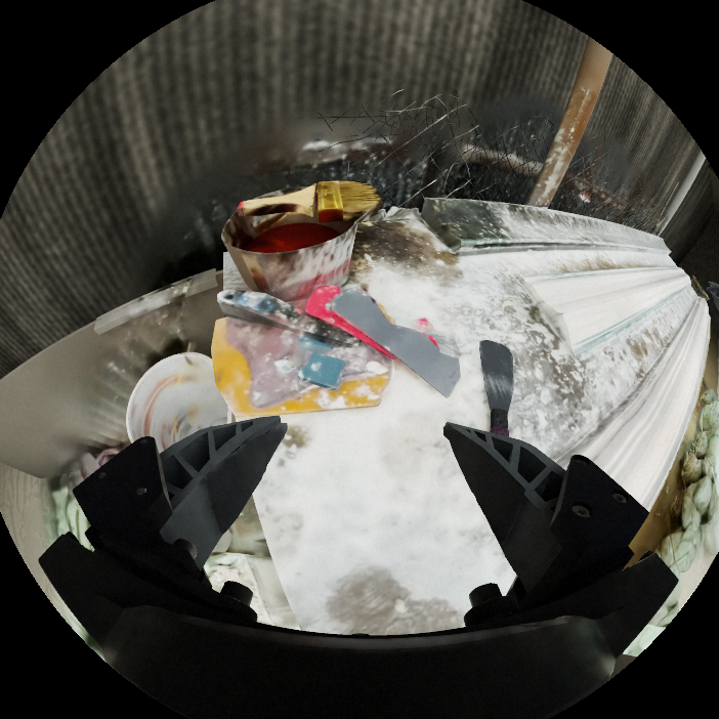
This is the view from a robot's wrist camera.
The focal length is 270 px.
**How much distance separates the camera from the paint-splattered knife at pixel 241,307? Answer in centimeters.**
27.5 centimeters or so.

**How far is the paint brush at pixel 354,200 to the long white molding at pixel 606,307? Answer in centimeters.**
Roughly 46.6 centimeters.

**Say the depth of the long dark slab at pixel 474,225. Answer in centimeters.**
The camera is 41.5 centimeters from the long dark slab at pixel 474,225.

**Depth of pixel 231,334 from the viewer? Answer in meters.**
It's 0.278 meters away.

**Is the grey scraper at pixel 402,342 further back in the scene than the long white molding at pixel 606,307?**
no

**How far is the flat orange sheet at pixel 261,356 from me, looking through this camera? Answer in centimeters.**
It's roughly 26.6 centimeters from the lens.

